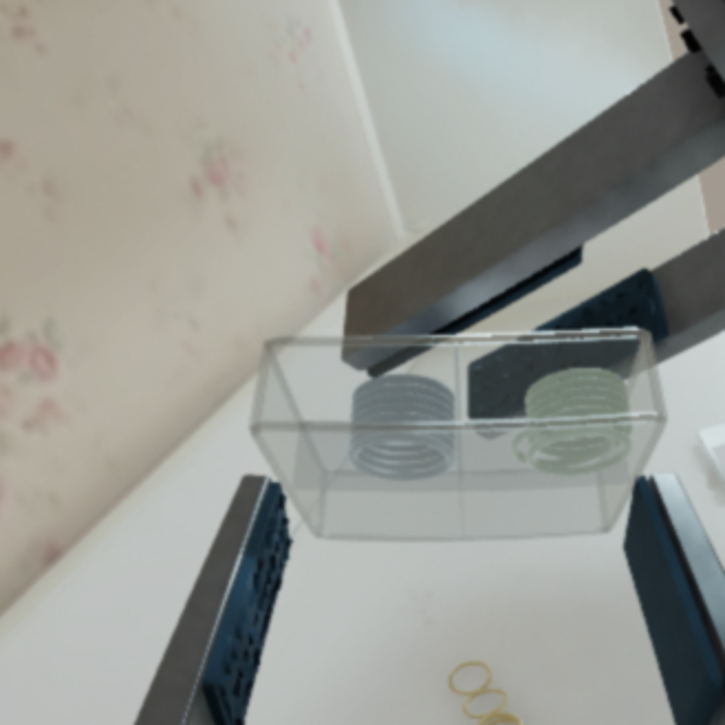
The distance from the camera to the small clear plastic box @ 556,472 is 13 centimetres.
The estimated distance from point 556,208 to the small clear plastic box @ 556,472 is 5 centimetres.
Seen from the camera, point 690,172 lies at a depth of 10 centimetres.
